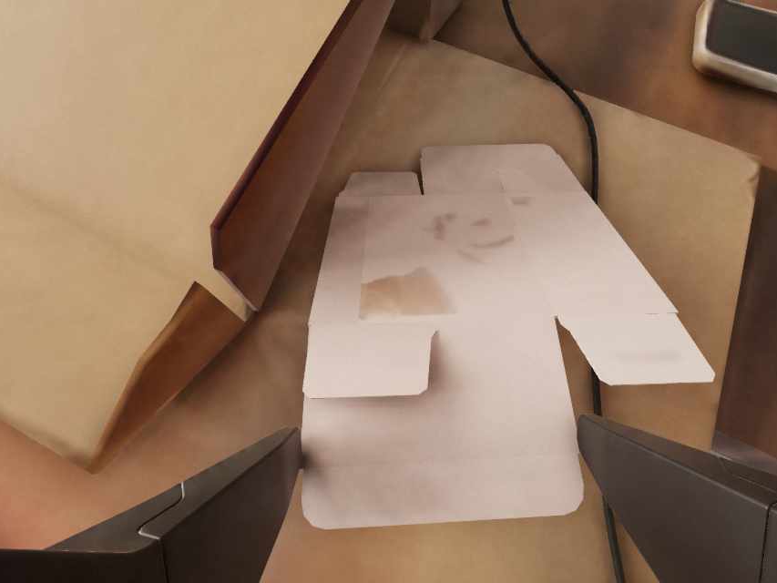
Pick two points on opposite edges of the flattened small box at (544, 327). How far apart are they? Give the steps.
True span: about 12.2 cm
Edges: (307, 342), (679, 320)
Span in pixels = sqrt((679 - 307)^2 + (342 - 320)^2) = 373 px
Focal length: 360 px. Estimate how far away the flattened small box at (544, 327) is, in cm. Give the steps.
Depth = focal length * true span / span in pixels = 360 * 12.2 / 373 = 11.8 cm
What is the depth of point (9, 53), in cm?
20.2
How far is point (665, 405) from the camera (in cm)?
16.8
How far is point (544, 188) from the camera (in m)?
0.183
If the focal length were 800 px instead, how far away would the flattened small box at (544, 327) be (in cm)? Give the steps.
Depth = focal length * true span / span in pixels = 800 * 12.2 / 373 = 26.2 cm
